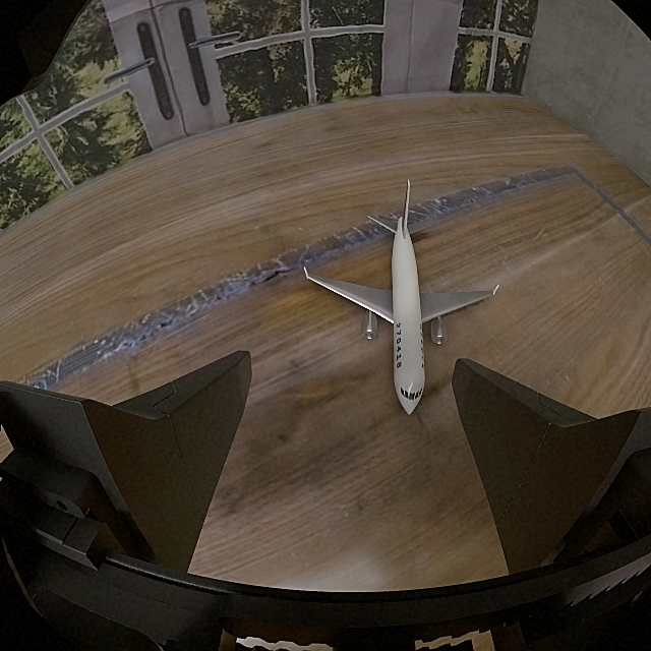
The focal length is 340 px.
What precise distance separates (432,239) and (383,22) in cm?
35.4

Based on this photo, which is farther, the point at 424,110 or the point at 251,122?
the point at 424,110

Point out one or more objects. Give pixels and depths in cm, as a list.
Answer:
- toy airplane [410, 310]: 18.4 cm

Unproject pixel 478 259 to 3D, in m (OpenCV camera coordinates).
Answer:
(0.118, -0.051, 0.238)

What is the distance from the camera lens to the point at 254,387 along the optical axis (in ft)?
0.607

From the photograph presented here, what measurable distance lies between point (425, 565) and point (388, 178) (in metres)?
0.302

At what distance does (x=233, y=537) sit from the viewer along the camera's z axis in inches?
5.56

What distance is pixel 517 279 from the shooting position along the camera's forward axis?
229 mm

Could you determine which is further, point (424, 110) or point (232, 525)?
point (424, 110)

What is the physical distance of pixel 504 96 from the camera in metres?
0.482

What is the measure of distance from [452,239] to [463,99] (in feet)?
1.257

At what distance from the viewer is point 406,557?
13.6 centimetres

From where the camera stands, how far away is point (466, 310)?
0.699 feet

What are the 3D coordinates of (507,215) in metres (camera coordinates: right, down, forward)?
(0.168, -0.102, 0.271)

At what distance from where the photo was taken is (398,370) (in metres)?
0.170

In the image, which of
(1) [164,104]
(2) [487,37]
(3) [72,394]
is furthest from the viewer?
(2) [487,37]

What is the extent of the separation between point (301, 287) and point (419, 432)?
11.8 cm

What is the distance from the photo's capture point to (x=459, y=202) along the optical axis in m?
0.276
